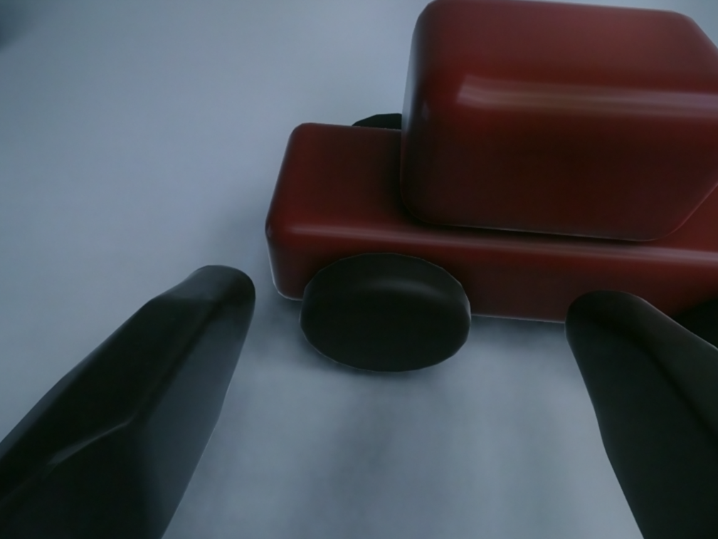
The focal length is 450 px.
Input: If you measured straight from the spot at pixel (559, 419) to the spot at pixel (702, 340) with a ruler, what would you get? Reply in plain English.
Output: The distance of the spot at pixel (559, 419) from the spot at pixel (702, 340) is about 0.065m.
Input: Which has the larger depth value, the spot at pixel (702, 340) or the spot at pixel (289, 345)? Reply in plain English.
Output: Of the spot at pixel (702, 340) and the spot at pixel (289, 345), the one farther from the camera is the spot at pixel (289, 345).
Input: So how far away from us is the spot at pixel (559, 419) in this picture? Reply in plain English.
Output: The depth of the spot at pixel (559, 419) is 0.132m.
